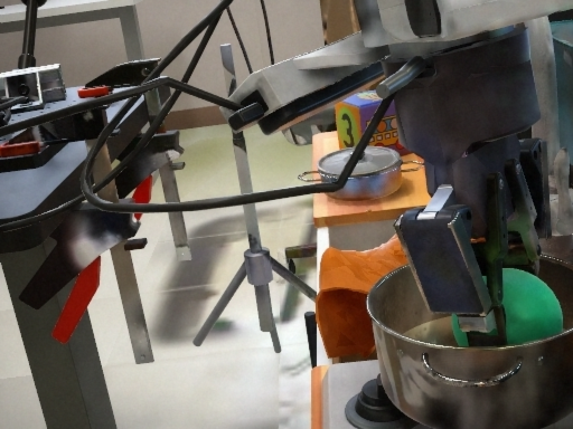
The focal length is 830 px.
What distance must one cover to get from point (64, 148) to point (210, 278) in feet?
5.00

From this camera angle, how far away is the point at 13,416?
1.73m

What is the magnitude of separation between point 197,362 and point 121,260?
111.0 centimetres

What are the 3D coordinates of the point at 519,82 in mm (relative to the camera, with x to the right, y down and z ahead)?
(113, -64, 403)

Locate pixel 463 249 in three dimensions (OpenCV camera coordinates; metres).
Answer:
(0.083, 0.017, 0.391)

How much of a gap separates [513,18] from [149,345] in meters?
0.56

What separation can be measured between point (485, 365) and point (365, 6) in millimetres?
188

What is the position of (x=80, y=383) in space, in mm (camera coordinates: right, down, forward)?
(-231, 190, 930)

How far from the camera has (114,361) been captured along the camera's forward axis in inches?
75.14

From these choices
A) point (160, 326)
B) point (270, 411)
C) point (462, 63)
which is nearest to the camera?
point (462, 63)

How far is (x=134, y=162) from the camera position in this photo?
3.309 feet

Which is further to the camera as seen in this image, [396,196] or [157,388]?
[157,388]

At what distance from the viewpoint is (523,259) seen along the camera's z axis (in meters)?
0.47

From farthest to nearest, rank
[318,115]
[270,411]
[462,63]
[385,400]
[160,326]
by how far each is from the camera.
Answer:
1. [160,326]
2. [318,115]
3. [270,411]
4. [385,400]
5. [462,63]

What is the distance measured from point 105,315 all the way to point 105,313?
15 mm

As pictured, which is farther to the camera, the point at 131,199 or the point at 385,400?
the point at 131,199

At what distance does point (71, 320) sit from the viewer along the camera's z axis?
2.602ft

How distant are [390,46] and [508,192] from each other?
10.4 cm

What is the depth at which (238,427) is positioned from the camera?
1.58m

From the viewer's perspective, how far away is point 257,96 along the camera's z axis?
1.359ft

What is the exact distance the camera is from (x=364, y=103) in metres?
1.07

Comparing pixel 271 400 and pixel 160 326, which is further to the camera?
pixel 160 326

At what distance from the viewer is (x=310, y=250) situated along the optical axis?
2.16m
